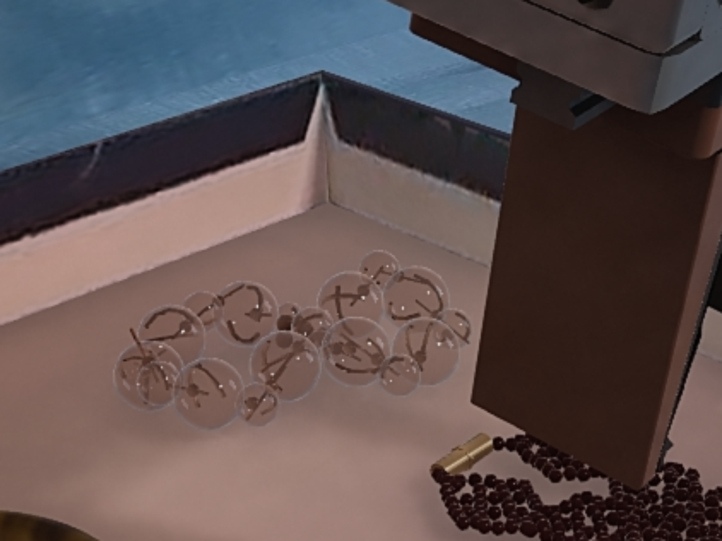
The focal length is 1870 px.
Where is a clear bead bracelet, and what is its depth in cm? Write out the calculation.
Pixel: (414, 348)
Edge pixels: (114, 385), (456, 308)
Size in pixels = √((456 − 114)² + (385 − 308)²) = 351 px
Real size ≈ 6.2 cm
Distance from the camera = focal length × real size / size in pixels = 1870 × 6.2 / 351 = 33.0 cm
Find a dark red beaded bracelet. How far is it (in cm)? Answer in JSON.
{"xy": [669, 516], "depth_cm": 28.6}
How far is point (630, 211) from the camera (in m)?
0.222
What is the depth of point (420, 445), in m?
0.315
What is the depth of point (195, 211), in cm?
38.5
